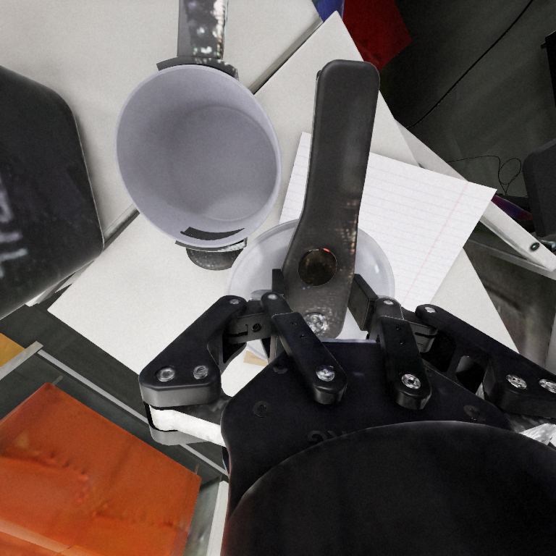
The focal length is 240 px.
**What depth does the camera see the point at (117, 310) at in meters?**
0.324

**the depth at the point at (121, 190) in meters?**
0.264

**Need to know if the point at (161, 113) is further from the camera than the point at (275, 169). Write 1 for yes and 0 for no.**
0

**What distance is the grey saucepan at (190, 117) from the camera at in meters?**
0.233

**Can you tell me whether the point at (137, 200) or the point at (163, 365) is closer to the camera?**
point at (163, 365)

